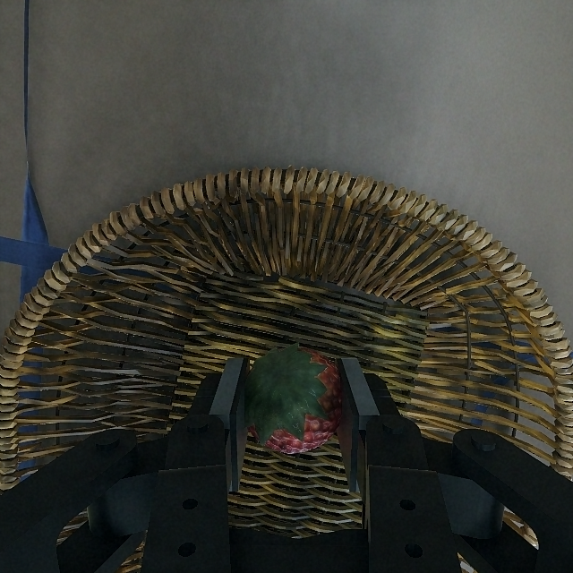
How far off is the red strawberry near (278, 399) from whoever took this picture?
12.3 cm

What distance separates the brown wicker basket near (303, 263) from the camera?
17.1 cm

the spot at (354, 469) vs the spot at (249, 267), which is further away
the spot at (249, 267)

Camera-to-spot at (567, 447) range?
15.7 cm

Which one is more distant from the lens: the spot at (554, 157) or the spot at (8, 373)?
the spot at (554, 157)

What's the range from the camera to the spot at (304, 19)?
15.8 cm

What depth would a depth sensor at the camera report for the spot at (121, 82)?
16.4 cm

